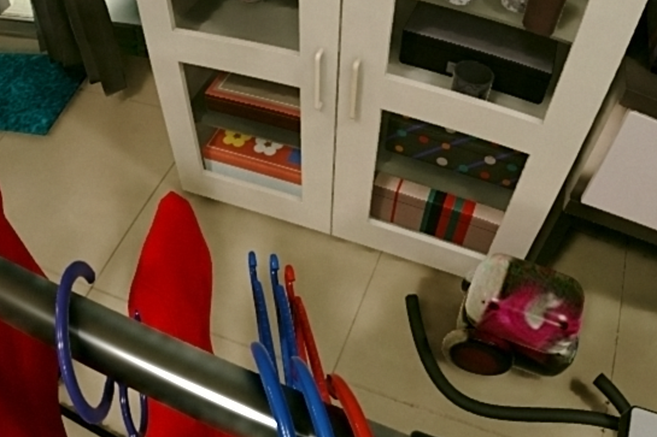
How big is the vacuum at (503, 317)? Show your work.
Actual span ~ 25.0 cm
Edges: (461, 305), (578, 340)
Span in pixels = sqrt((578 - 461)**2 + (340 - 305)**2) = 122 px
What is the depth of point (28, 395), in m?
0.51
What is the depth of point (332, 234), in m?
1.35
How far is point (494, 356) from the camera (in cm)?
112.7
